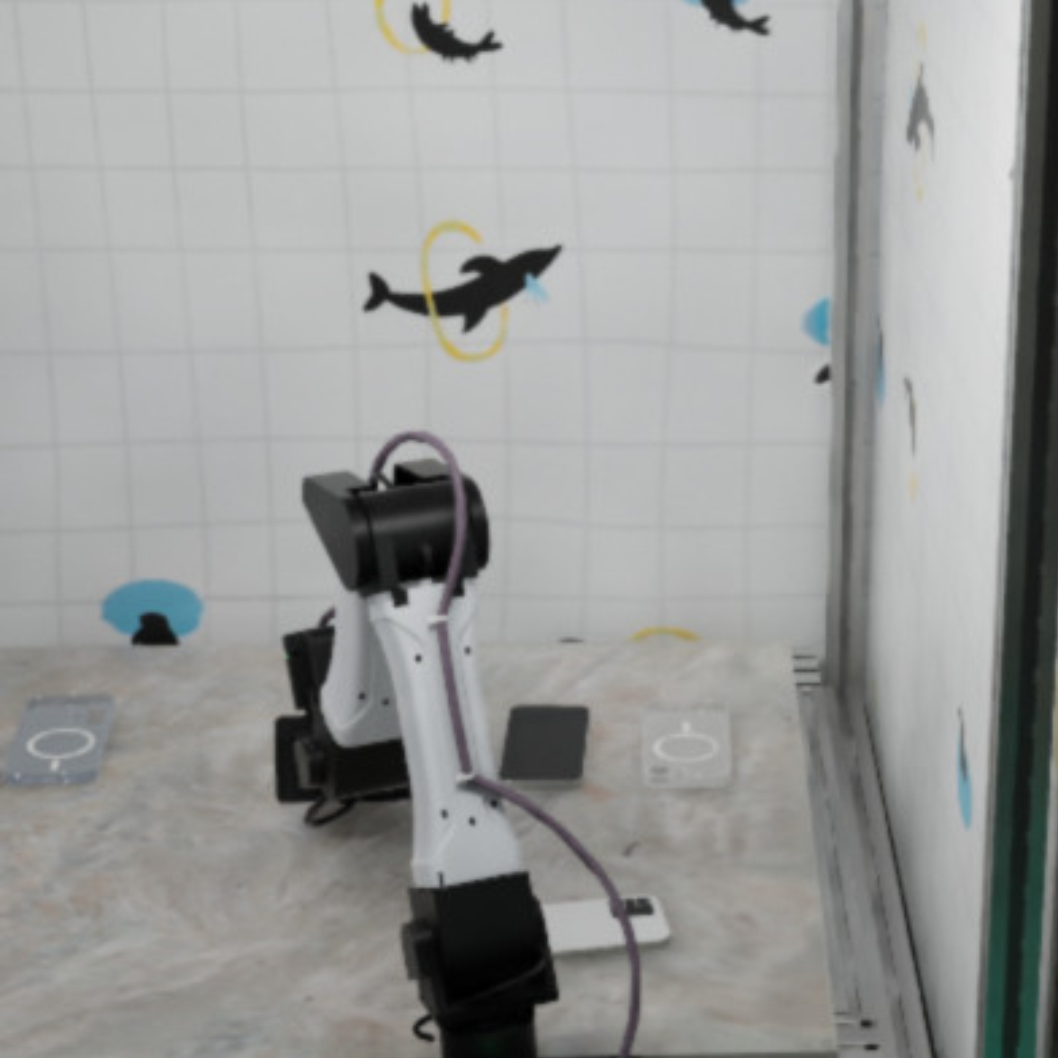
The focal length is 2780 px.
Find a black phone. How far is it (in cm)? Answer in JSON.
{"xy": [541, 743], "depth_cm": 234.8}
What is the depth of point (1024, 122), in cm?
134.9
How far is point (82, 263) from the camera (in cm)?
242.5
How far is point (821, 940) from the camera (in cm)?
207.2
